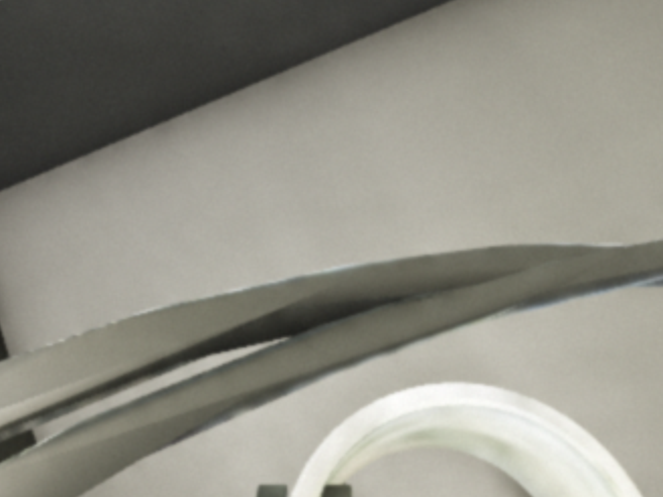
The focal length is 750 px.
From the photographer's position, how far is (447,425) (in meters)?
0.187

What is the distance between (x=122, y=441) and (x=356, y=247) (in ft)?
0.746

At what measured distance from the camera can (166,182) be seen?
29.3 centimetres

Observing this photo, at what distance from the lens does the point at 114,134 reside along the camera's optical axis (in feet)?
0.975

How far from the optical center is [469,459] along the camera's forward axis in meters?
0.246

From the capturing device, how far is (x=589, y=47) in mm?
306

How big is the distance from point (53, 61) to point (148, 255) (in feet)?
0.242

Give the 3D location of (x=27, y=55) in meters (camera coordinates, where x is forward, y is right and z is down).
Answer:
(0.246, -0.097, -0.061)

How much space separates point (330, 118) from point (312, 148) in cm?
1.5

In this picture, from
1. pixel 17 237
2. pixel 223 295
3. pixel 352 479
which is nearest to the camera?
pixel 223 295

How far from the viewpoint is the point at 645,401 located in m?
0.250

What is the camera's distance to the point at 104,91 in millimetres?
275

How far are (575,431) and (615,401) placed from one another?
0.305 feet

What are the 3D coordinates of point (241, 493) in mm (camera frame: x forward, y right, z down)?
(245, -30, 82)

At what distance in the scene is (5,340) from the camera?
0.271 metres

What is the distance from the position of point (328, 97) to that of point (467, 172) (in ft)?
0.208

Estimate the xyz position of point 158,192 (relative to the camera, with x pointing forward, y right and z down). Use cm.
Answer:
(29.2, -6.7, -2.1)

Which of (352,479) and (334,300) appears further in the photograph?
(352,479)

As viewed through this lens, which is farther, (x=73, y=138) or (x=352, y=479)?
(x=73, y=138)

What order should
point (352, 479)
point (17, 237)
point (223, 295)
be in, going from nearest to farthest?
1. point (223, 295)
2. point (352, 479)
3. point (17, 237)

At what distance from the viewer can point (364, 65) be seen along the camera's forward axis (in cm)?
30.9

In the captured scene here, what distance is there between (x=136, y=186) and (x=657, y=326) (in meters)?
0.198
